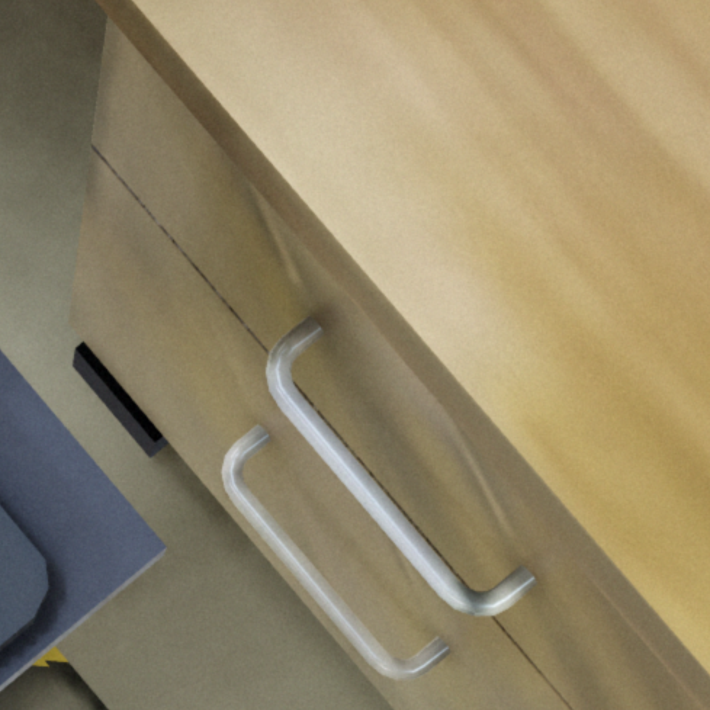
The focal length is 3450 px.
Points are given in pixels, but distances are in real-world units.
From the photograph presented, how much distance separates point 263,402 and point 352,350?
0.547 ft

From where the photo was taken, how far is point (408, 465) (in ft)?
3.409

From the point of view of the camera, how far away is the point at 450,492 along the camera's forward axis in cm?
101.7

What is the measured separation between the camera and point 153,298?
1.196m

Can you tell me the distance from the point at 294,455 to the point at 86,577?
53.3 cm

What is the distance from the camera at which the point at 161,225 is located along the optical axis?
1.099m

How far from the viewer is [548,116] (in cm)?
67.3

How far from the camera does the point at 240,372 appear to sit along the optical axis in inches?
45.56

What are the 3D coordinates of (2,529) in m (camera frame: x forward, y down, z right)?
(0.636, 0.032, -0.065)

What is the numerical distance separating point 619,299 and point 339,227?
5.6 cm

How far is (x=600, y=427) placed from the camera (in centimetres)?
66.3

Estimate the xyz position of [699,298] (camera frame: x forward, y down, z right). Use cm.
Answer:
(67.0, -1.1, 6.7)

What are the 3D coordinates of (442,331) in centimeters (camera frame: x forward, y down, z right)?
(66.3, -0.4, 1.7)

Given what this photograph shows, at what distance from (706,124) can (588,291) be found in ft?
0.136

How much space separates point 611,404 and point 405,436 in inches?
13.92

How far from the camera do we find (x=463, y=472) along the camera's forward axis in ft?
3.233

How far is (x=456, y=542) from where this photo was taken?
1.057 metres

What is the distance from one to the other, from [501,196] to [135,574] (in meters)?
0.102
